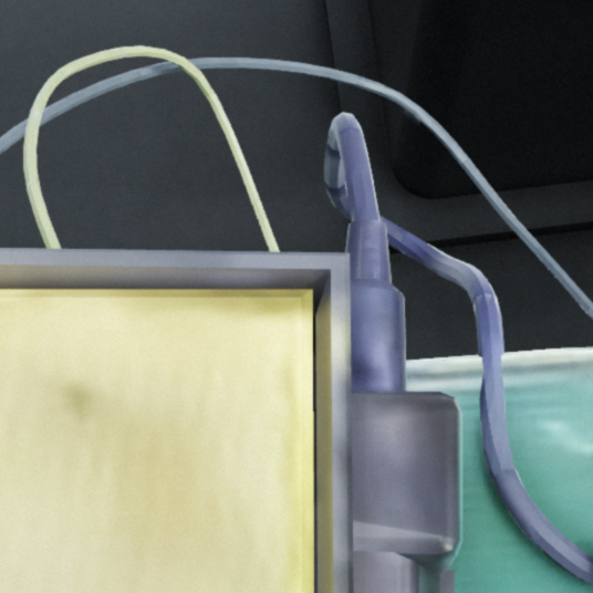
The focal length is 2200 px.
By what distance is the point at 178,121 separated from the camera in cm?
91.6

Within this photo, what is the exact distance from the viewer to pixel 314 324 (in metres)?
0.297

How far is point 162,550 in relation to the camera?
27.6 centimetres

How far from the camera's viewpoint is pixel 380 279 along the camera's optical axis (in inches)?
13.76

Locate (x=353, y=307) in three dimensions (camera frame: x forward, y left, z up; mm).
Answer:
(346, -9, -2)

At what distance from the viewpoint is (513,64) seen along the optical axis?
0.759 meters

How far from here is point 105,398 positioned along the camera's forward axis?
28.1 cm

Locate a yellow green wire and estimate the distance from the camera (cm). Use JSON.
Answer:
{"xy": [31, 160], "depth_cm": 39.8}

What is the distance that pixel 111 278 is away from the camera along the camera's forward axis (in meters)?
0.284

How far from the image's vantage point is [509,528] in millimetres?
380

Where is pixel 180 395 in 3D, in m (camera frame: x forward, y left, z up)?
(0.281, 0.015, -0.013)
